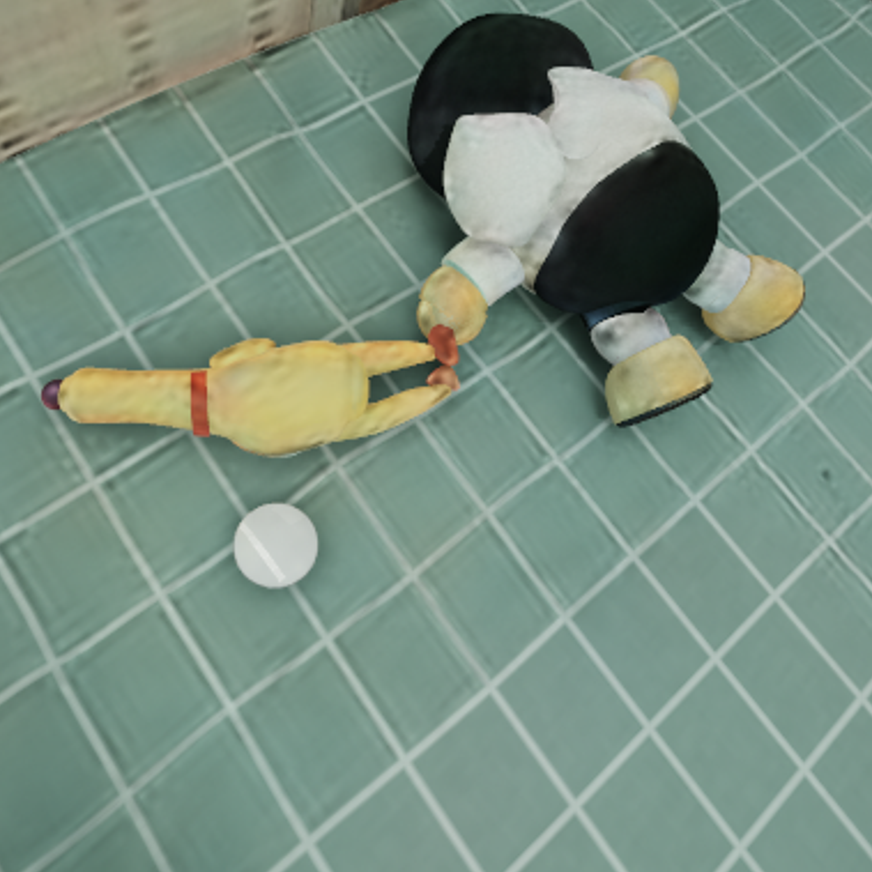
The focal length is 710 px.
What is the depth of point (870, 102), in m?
0.410
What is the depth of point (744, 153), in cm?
37.5
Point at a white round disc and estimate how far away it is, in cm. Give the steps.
Position in the image: (270, 541)
Edge pixels: (232, 546), (316, 546)
Size in the image = 316 - 232 = 84 px
Real size ≈ 2.9 cm
Depth = focal length * real size / size in the image = 710 * 2.9 / 84 = 24.5 cm
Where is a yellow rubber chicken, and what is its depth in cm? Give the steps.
Position in the image: (302, 380)
Edge pixels: (67, 412), (457, 383)
Size in the image = sqrt((457 - 67)^2 + (412 - 383)^2) = 391 px
Real size ≈ 14.3 cm
Depth = focal length * real size / size in the image = 710 * 14.3 / 391 = 26.0 cm
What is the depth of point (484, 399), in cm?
29.3
